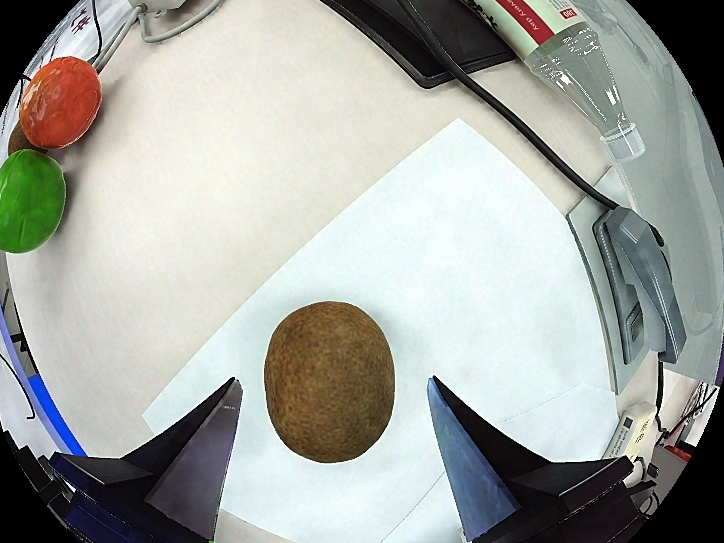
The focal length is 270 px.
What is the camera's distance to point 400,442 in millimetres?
133

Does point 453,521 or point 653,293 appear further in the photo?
point 453,521

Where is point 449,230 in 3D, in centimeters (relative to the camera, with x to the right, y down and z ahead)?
(4.5, -2.1, 13.0)

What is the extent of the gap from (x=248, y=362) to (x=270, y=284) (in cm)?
4.5

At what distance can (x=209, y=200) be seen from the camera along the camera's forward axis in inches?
4.87

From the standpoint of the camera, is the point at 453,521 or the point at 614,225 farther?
the point at 453,521

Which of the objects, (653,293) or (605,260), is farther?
(605,260)

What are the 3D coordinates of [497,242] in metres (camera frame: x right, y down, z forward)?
(0.074, -0.016, 0.132)

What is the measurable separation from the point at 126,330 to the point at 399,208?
0.612 ft

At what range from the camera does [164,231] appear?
0.402 ft

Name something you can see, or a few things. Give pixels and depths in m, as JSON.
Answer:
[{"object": "black cable", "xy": [524, 127], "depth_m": 0.125}, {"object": "water bottle", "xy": [529, 28], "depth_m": 0.089}, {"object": "green apple", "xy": [62, 196], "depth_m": 0.103}, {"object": "brown kiwi", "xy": [306, 389], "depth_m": 0.077}]

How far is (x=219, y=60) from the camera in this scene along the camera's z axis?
11.9 centimetres

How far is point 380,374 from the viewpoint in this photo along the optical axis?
88 millimetres

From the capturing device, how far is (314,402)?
77 millimetres

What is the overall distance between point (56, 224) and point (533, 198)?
1.123 ft

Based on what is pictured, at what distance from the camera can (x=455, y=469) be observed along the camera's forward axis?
0.069m

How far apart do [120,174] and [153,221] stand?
0.054m

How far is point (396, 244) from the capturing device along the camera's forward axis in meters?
0.129
